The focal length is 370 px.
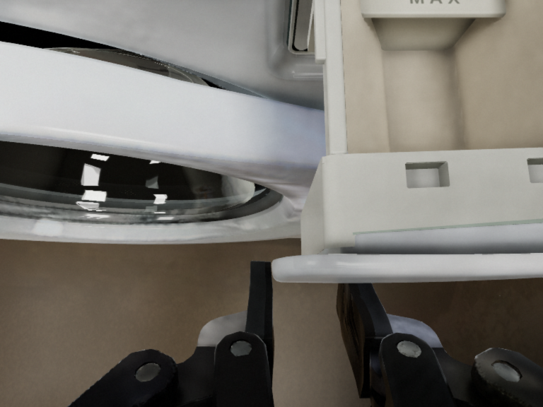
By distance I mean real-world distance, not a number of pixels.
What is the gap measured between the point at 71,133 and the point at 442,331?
961 mm

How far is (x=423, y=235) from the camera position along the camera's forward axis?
74mm

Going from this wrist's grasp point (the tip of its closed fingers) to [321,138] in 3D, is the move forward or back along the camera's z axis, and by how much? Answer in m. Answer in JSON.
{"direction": "forward", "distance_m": 0.066}

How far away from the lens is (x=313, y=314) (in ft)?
2.957

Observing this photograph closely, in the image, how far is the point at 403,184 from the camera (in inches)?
3.00

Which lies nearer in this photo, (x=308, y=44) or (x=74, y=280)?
(x=308, y=44)

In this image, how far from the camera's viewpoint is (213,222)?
1.720 feet

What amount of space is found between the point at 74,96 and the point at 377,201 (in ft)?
0.445

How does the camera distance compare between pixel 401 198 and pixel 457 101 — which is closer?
pixel 401 198

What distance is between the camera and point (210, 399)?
77mm

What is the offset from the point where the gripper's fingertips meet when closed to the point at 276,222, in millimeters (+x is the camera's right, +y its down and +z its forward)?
(-6, -7, 302)

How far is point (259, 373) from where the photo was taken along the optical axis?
0.076 metres

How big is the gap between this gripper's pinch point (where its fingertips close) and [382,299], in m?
0.851

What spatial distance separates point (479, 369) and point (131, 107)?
0.153 meters

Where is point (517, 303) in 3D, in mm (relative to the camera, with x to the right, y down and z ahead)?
(611, 249, 914)

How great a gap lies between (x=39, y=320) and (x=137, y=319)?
9.31 inches

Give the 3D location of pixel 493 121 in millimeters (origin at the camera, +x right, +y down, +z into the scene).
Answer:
(70, -26, 117)

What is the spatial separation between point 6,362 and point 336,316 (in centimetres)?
79.2

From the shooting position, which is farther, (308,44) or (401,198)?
(308,44)

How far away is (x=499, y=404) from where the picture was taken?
73mm

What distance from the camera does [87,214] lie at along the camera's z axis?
0.533 metres

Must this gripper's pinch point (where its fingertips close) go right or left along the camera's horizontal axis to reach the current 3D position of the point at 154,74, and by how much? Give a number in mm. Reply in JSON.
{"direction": "left", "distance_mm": 64}

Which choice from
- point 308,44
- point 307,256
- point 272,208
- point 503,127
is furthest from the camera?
point 272,208

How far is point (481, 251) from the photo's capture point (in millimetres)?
74

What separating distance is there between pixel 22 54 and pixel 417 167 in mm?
155

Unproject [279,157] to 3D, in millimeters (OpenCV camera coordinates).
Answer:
(4, -23, 184)

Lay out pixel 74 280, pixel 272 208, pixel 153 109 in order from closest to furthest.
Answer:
1. pixel 153 109
2. pixel 272 208
3. pixel 74 280
